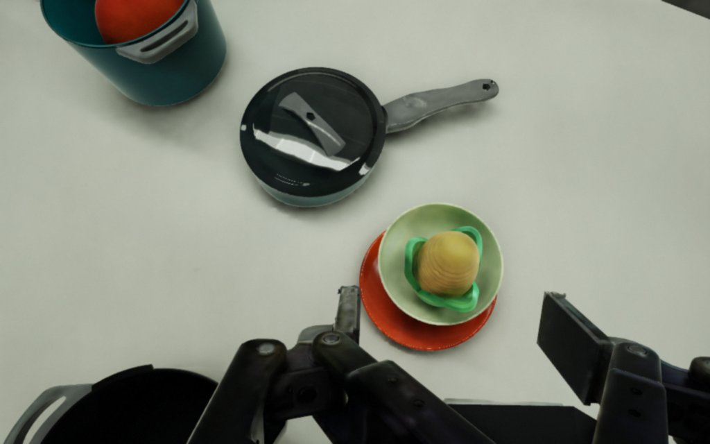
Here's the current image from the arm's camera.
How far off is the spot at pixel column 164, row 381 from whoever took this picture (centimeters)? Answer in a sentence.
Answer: The distance between the lens and the spot at pixel column 164, row 381 is 26.9 cm.
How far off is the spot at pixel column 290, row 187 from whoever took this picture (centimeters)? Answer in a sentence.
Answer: The distance between the lens and the spot at pixel column 290, row 187 is 29.2 cm.
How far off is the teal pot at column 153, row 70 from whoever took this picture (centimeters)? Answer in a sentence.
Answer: The distance between the lens and the teal pot at column 153, row 70 is 30.2 cm.
